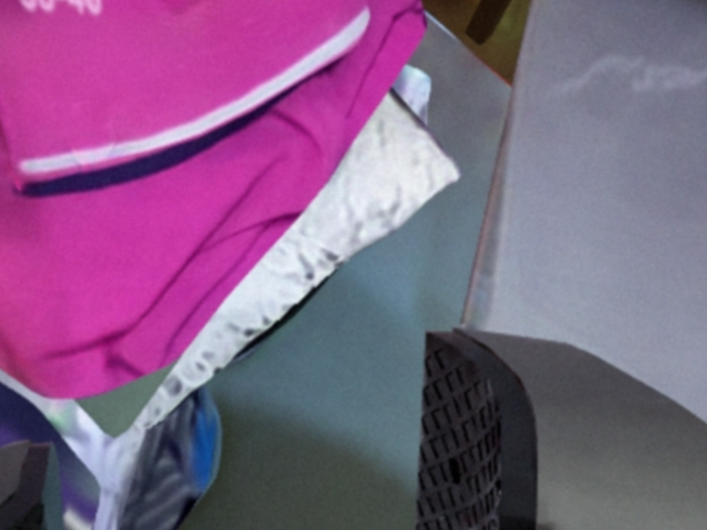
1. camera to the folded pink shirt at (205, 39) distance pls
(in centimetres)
about 25.0 cm
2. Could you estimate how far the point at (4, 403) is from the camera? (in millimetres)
about 262 mm
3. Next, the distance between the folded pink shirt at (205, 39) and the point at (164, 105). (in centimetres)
about 2.5 cm
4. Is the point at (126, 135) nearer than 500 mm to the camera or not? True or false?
true
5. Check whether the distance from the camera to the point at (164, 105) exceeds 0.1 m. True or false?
true
